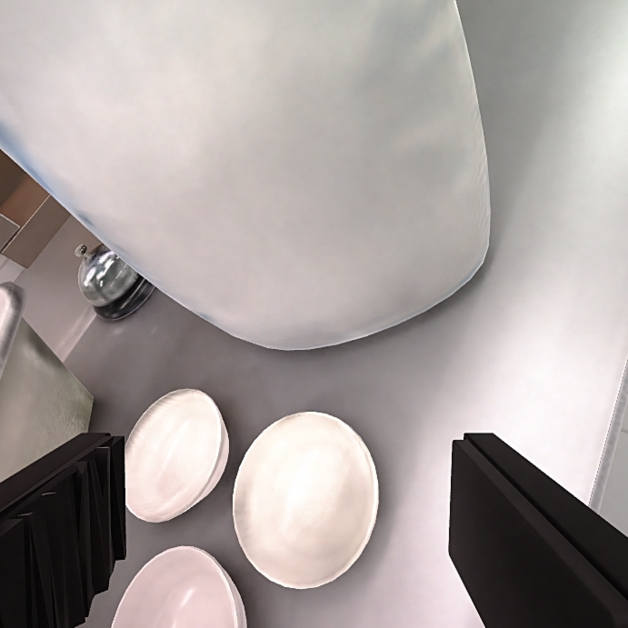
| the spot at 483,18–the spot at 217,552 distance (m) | 0.46 |
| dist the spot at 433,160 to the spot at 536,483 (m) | 0.12 |
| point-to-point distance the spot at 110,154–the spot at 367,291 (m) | 0.12 |
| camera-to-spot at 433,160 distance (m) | 0.15 |
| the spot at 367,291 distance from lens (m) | 0.18 |
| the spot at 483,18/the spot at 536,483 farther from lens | spot at 483,18 |
